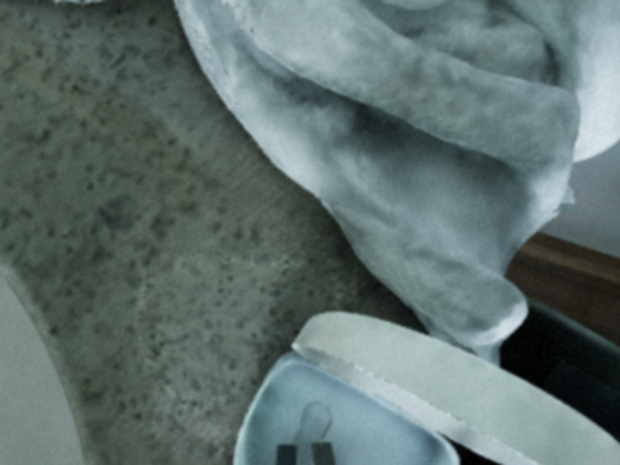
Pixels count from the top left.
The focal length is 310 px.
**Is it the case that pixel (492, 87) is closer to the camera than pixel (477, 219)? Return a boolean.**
true

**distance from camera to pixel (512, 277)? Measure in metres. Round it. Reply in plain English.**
That's 1.04 m.

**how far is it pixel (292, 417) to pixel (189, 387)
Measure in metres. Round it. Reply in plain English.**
About 0.04 m, straight-line.

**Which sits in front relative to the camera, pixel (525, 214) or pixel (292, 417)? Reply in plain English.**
Pixel (292, 417) sits closer.

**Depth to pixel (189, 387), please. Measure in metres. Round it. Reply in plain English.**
0.12 m, roughly.

